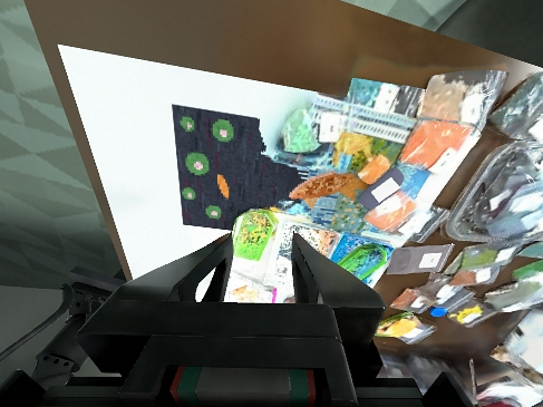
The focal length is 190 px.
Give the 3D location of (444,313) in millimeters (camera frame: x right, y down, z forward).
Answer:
(311, 199, 342)

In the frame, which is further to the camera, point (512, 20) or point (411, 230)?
point (512, 20)

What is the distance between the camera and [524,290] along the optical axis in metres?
0.306

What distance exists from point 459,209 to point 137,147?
396 mm

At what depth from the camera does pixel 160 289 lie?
0.062 meters

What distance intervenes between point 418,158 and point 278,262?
8.61 inches

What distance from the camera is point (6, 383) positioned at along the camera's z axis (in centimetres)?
4.0

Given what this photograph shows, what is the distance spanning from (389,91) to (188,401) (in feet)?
0.800

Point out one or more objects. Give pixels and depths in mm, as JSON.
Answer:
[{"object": "yellow packet", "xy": [411, 333], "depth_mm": 357}, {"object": "green tray", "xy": [244, 242], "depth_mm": 272}, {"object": "red orange packet", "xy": [452, 142], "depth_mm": 201}, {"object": "reddish-brown packet", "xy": [417, 303], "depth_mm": 324}, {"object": "white rectangular sheet", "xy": [152, 133], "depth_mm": 209}]

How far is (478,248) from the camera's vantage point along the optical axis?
27.2 centimetres

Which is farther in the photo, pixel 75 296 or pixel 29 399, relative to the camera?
pixel 75 296

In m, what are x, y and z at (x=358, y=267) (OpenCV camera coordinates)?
(0.131, 0.096, 0.289)

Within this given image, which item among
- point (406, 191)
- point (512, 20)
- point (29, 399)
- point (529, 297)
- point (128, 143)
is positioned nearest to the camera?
point (29, 399)

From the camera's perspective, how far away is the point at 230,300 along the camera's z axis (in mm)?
332

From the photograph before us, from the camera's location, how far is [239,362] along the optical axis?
0.137 feet

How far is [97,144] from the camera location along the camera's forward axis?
0.708ft

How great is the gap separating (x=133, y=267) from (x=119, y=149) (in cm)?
18.5

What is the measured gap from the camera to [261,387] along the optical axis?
3.9 centimetres
